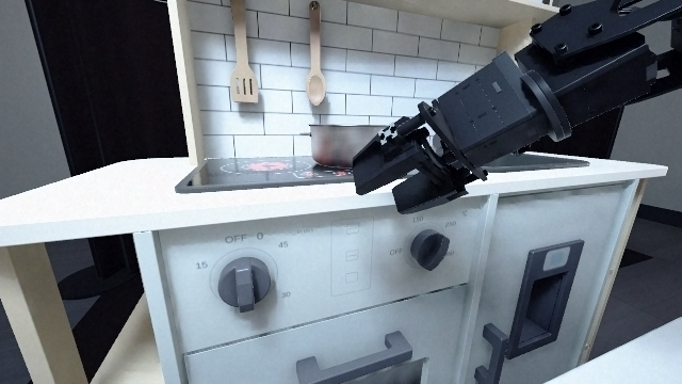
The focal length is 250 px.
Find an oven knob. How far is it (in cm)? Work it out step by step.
Location: (423, 250)
Edges: (418, 264), (439, 232)
Apparent span = √((439 − 418)² + (264 − 232)²) = 38 px
Actual span ≈ 3.8 cm
Distance = focal length × actual span / apparent span = 250 × 3.8 / 38 = 25.0 cm
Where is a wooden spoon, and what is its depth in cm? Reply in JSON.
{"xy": [317, 80], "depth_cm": 41.7}
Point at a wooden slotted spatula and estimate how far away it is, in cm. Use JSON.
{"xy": [240, 26], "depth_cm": 36.3}
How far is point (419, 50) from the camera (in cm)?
49.1
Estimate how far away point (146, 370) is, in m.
0.258
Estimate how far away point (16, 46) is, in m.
1.153
